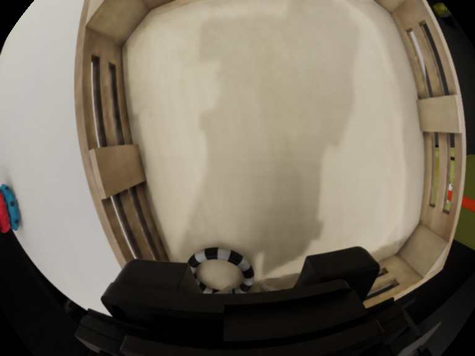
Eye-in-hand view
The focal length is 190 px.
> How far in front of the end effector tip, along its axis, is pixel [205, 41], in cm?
3.2 cm
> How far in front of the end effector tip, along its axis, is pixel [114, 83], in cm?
2.5 cm
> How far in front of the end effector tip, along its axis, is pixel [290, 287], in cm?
1.1 cm
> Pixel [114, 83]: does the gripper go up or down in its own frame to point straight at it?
Up
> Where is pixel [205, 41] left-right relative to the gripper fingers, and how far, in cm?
3.1 cm left
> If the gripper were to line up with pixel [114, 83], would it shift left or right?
Left
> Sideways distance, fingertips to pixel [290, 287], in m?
0.044 m right
